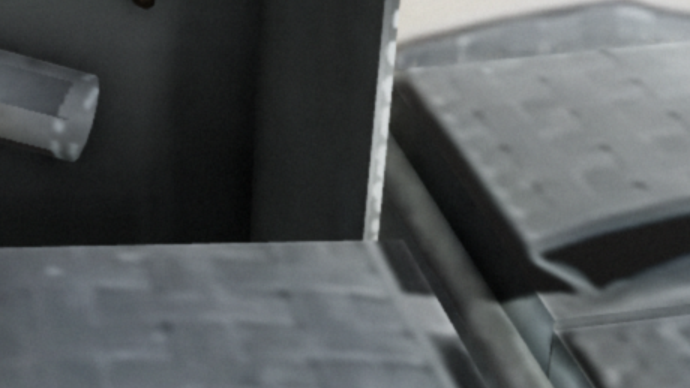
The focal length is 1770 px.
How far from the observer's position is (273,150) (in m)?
0.59

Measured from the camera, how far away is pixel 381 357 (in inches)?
15.60

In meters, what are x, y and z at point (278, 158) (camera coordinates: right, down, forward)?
(-0.022, -0.012, 0.588)

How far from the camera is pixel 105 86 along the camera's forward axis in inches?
23.96

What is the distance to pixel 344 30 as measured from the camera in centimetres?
48.7

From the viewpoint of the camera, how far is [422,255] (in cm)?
53.6

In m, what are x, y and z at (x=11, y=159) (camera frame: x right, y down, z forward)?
(-0.116, -0.012, 0.612)

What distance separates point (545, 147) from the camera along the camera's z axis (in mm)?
573

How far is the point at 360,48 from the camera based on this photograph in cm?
46.9

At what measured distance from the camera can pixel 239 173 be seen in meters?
0.63

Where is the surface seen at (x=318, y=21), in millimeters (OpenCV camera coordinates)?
(-8, -50, 518)

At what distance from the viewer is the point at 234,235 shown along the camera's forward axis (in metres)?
0.65

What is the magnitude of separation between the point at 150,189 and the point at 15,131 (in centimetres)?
6.8

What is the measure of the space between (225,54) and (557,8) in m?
0.13
